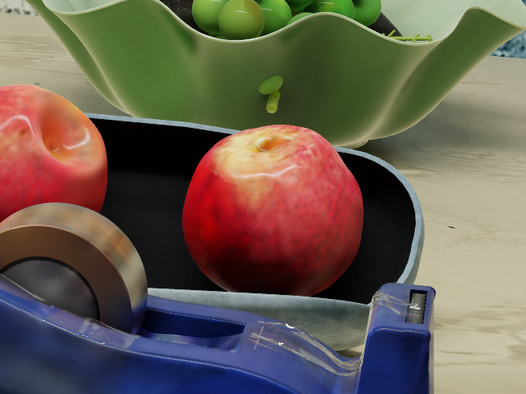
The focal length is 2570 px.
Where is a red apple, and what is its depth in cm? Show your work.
Pixel: (312, 215)
Opposite edges: (183, 203), (363, 214)
Apparent size = sqrt((363 - 183)**2 + (214 - 203)**2) = 180 px
True size ~ 5.6 cm
Distance = focal length * true size / apparent size = 2570 * 5.6 / 180 = 80.0 cm
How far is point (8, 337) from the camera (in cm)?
57.9
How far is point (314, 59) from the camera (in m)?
1.042
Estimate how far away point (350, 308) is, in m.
0.743
